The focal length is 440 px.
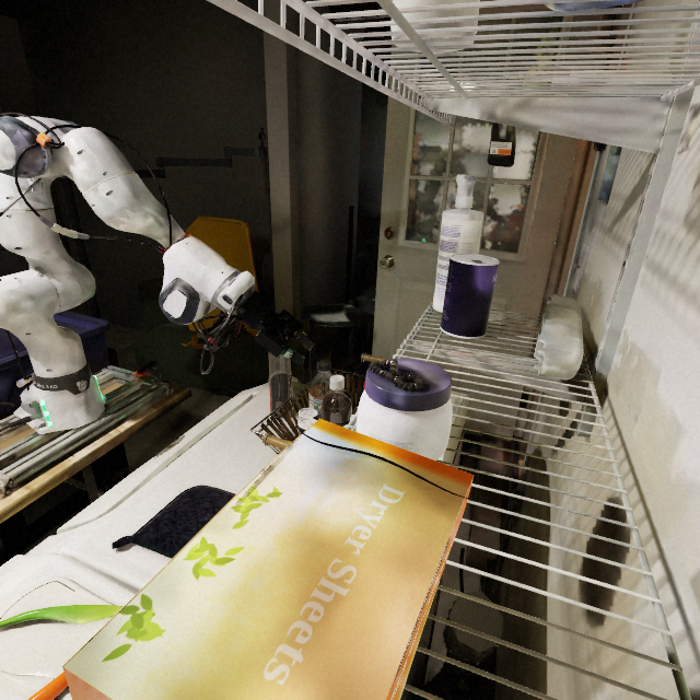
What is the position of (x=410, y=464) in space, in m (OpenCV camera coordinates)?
(0.036, 0.067, 0.256)

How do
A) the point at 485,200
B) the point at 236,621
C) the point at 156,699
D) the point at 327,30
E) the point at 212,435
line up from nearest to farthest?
the point at 156,699, the point at 236,621, the point at 327,30, the point at 212,435, the point at 485,200

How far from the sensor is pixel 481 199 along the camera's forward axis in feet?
6.41

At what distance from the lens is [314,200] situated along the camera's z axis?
2635mm

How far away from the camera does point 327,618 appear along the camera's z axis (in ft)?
0.54

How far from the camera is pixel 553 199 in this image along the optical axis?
1827 mm

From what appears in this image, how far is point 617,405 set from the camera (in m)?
0.61

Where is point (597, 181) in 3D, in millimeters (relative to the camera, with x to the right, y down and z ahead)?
(579, -395, 1020)

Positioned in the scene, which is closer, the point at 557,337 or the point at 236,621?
the point at 236,621

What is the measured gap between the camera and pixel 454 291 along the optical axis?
0.77m

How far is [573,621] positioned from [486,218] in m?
1.69

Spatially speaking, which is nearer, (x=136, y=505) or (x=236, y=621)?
(x=236, y=621)

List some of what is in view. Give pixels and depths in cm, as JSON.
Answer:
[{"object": "dark purple canister", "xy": [466, 294], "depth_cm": 75.9}, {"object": "dark coiled rings", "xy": [398, 383], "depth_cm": 42.6}, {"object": "basket", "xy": [280, 445], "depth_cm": 76.3}]

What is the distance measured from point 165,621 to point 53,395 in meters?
1.11

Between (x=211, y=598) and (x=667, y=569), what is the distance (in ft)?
1.34

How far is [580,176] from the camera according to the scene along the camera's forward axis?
1775 millimetres

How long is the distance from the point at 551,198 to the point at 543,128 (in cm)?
139.8

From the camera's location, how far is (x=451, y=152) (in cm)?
193.6
